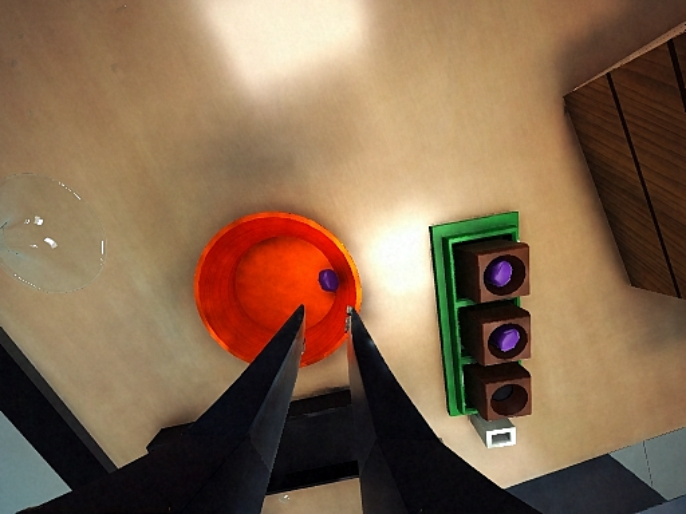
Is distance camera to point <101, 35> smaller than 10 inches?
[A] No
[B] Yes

[B]

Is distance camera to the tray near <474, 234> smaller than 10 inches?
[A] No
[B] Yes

[B]

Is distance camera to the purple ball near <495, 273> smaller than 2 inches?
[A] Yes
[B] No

[B]

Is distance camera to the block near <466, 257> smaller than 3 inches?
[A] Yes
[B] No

[B]

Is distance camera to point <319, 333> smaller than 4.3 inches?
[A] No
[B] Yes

[A]

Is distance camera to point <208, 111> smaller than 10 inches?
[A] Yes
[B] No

[A]

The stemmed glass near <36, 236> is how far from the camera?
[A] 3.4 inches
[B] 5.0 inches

[B]

